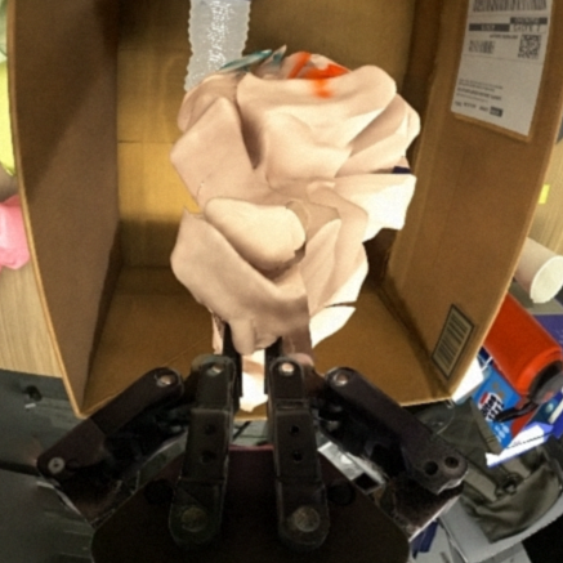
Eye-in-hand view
foreground pick, the peach cloth seen at 289,144 vs the point at 223,552: The point at 223,552
Distance (the orange red bottle seen at 505,343, the peach cloth seen at 289,144): 0.459 m
farther from viewpoint the point at 276,31 vs the orange red bottle seen at 505,343: The orange red bottle seen at 505,343
more distant of the point at 132,392 / the point at 61,320: The point at 61,320
